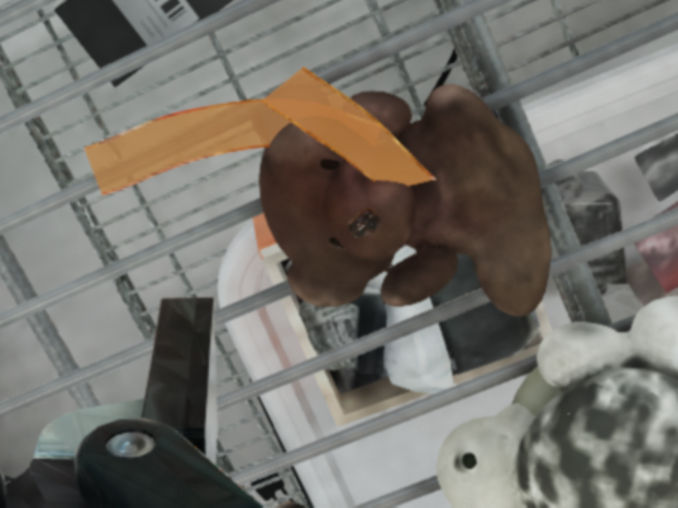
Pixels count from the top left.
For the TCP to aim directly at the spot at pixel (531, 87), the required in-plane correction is 26 millimeters to the right and 18 millimeters up.
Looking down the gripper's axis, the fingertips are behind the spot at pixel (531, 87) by 78 millimeters.
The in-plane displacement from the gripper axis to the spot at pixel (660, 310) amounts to 52 millimeters to the right and 24 millimeters down.
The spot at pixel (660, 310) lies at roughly 234 millimeters from the camera.
